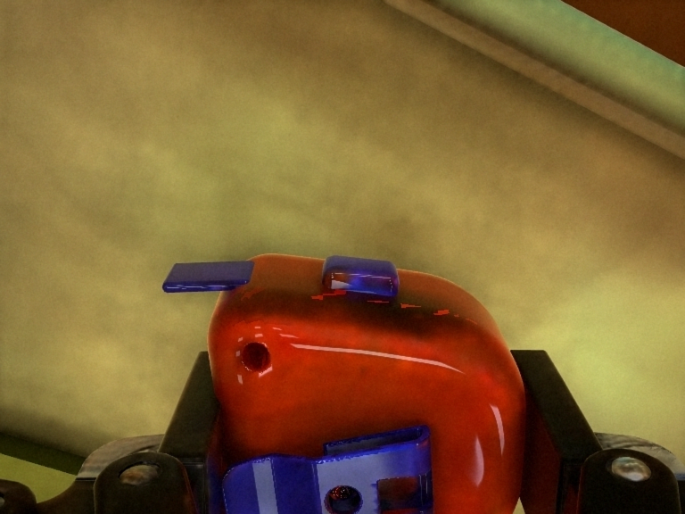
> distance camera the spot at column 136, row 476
About 0.094 m from the camera.
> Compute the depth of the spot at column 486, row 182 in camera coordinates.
Roughly 0.155 m from the viewpoint.
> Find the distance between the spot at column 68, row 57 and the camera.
It's 0.146 m away.
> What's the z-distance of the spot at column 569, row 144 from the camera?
Looks like 0.152 m.
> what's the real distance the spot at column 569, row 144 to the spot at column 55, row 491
Around 0.136 m, point to point.
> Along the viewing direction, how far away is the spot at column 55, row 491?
About 0.164 m.
